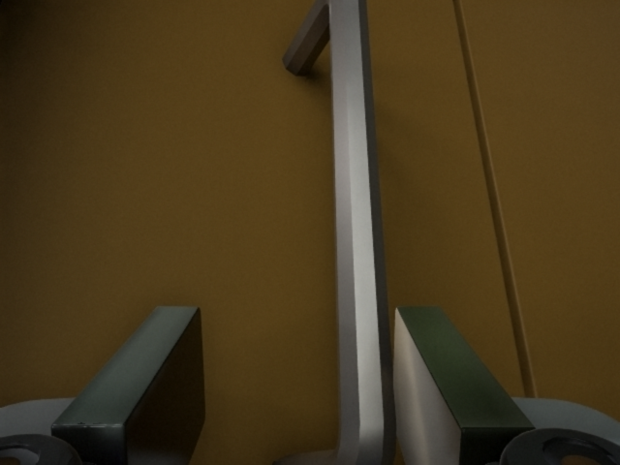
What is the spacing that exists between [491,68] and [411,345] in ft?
0.586

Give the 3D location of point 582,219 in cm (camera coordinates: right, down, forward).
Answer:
(10.7, -0.5, 19.8)

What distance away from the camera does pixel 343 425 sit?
83mm

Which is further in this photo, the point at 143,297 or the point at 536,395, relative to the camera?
the point at 536,395

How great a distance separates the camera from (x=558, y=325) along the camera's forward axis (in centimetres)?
16.6

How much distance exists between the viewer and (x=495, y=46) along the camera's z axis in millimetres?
223

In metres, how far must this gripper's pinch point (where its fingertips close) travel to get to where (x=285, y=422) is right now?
0.034

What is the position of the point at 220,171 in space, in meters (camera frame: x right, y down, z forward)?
(-0.024, -0.016, 0.132)

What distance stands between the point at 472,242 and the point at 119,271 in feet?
0.358

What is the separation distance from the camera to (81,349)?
10.1 cm

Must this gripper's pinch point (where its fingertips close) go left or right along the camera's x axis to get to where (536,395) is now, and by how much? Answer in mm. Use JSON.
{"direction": "right", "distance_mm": 69}

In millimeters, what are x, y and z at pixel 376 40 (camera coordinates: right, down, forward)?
(25, -71, 186)

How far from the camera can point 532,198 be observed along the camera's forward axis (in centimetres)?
18.9

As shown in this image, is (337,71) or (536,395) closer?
(337,71)

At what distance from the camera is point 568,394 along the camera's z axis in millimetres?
155

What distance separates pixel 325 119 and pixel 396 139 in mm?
27

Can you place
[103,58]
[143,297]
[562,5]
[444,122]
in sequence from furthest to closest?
[562,5] > [444,122] > [103,58] > [143,297]

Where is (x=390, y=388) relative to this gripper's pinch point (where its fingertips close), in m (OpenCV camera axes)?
(0.015, 0.005, -0.001)

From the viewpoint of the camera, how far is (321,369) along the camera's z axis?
0.400ft

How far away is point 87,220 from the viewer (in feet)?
0.366

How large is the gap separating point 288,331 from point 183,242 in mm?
33

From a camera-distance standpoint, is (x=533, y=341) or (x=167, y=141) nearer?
(x=167, y=141)

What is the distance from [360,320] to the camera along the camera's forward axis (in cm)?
8.8

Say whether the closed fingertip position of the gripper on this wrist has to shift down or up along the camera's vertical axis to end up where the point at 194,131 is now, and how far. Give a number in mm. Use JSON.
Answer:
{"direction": "up", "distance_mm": 49}

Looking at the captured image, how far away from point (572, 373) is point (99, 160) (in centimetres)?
15.3

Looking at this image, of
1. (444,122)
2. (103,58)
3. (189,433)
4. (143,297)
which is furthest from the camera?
(444,122)

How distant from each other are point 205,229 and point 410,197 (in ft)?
0.226
